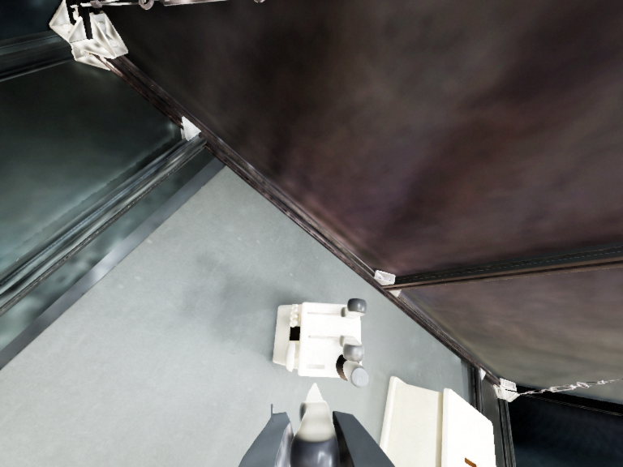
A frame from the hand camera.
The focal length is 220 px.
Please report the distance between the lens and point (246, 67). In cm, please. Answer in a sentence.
Point (246, 67) is at a depth of 24.6 centimeters.
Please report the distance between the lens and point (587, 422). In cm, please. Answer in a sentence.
Point (587, 422) is at a depth of 53.6 centimeters.
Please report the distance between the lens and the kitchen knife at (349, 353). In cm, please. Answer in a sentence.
The kitchen knife at (349, 353) is at a depth of 17.5 centimeters.
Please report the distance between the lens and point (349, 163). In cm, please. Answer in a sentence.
Point (349, 163) is at a depth of 29.1 centimeters.
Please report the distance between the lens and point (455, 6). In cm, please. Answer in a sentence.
Point (455, 6) is at a depth of 16.0 centimeters.
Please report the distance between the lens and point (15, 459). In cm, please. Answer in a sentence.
Point (15, 459) is at a depth of 16.6 centimeters.
